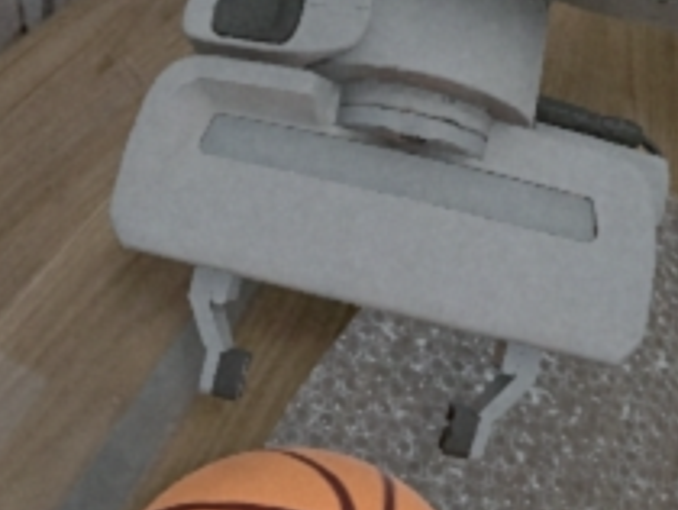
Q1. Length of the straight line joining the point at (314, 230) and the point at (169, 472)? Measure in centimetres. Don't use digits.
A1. thirteen centimetres

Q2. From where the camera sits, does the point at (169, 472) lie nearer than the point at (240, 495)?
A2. nope

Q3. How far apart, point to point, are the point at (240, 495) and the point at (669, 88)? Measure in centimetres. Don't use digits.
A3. fifty-two centimetres

